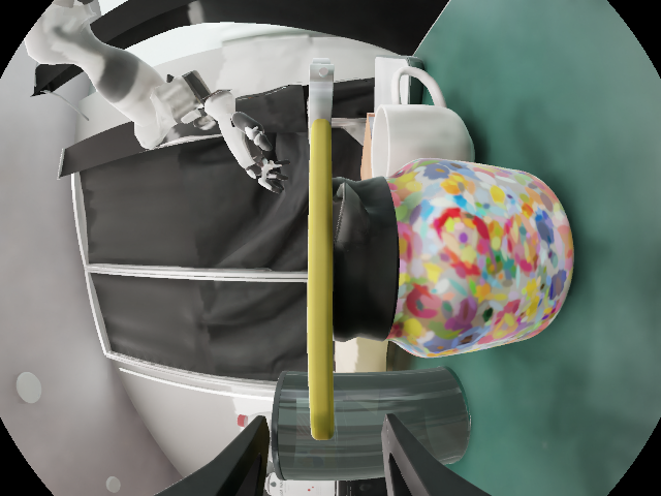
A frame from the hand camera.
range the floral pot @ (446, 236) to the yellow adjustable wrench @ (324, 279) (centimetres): 5
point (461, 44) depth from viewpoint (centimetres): 17
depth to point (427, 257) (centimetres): 10
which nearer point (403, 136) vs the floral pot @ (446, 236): floral pot @ (446, 236)
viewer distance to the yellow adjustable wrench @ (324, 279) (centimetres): 9
